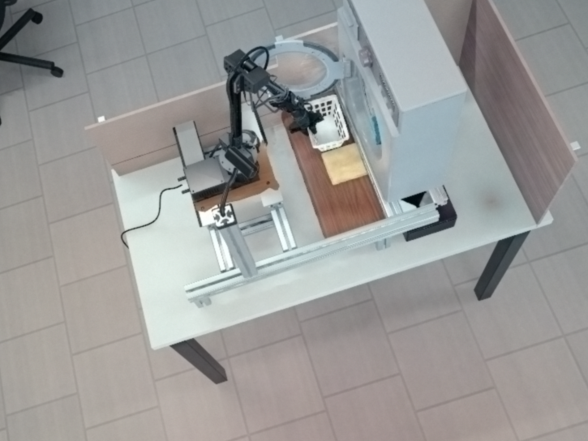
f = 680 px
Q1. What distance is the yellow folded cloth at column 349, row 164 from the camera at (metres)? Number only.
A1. 1.90

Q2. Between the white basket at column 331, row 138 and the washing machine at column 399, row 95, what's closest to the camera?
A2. washing machine

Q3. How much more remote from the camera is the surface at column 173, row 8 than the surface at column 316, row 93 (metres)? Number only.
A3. 1.43

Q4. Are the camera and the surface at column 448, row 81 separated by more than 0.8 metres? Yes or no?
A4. Yes.

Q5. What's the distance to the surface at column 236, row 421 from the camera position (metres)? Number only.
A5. 2.51

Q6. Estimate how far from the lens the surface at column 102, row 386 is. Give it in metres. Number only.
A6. 2.61

